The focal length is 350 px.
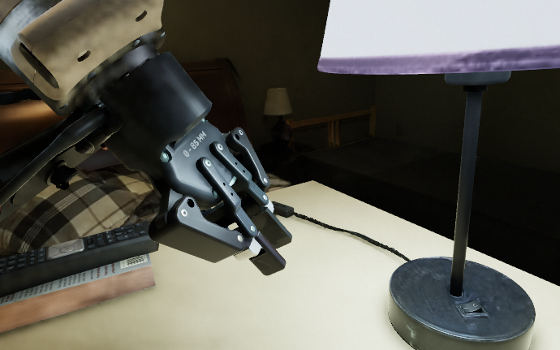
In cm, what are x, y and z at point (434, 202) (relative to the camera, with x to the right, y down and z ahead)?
(77.8, 13.9, 176.3)

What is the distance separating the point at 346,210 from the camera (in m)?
0.580

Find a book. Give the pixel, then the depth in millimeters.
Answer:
(20,316), 354 millimeters

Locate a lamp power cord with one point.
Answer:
(395, 252)

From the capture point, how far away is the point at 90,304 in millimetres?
381

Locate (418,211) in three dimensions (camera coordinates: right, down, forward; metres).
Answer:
(0.714, 0.189, 1.807)

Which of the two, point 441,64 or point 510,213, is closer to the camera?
point 441,64

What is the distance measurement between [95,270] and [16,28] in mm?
291

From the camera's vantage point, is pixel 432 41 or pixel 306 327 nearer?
pixel 432 41

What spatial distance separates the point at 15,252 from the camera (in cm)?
131.8

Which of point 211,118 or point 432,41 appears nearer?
point 432,41

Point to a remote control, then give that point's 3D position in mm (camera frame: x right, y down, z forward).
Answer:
(40, 271), at (-253, 102, 368)

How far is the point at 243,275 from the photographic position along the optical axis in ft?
1.382

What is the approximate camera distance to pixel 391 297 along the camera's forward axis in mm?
326

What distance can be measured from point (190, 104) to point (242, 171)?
0.229 feet

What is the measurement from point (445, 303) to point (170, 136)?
27.1 cm

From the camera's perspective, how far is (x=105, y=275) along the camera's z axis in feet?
1.266

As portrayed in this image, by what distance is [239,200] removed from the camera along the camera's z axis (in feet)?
0.821

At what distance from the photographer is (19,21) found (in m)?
0.182

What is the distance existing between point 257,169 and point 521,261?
1.544 meters
